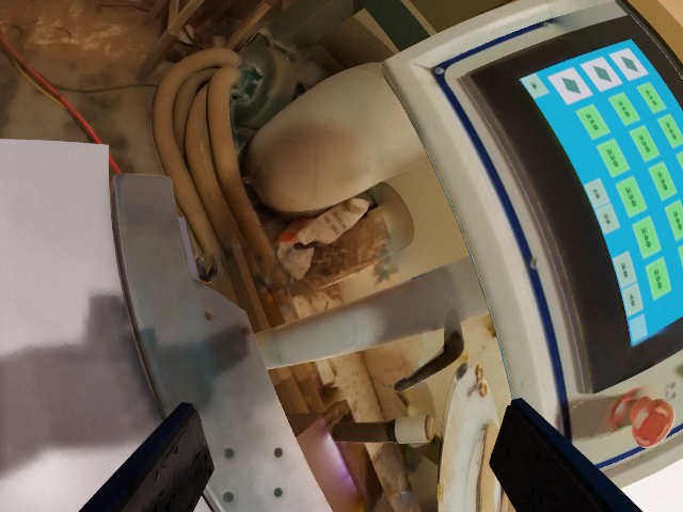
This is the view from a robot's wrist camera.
- Straight-line distance, the steel infeed fence seen at <232, 380> to the printed sack seen at <288, 243>? Reply in plain English.
- The vector from the steel infeed fence seen at <232, 380> to the printed sack seen at <288, 243> has a length of 1400 millimeters.
- What's the depth to the printed sack seen at <288, 243>? Reply in plain English.
- Looking through the camera, the printed sack seen at <288, 243> is about 1602 millimeters away.
- Could you estimate how far the surface at <78, 350> is from the camera? Reply in plain English.
- Seen from the camera, the surface at <78, 350> lies at a depth of 144 millimeters.
- The surface at <413, 113> is how far from the camera? Reply in plain English.
- The distance between the lens and the surface at <413, 113> is 221 millimeters.
- Say which is more distant from the camera: the surface at <210, 373> or the surface at <92, 479>. Reply in plain English.
- Comparing the surface at <210, 373> with the surface at <92, 479>, the object at greater depth is the surface at <210, 373>.
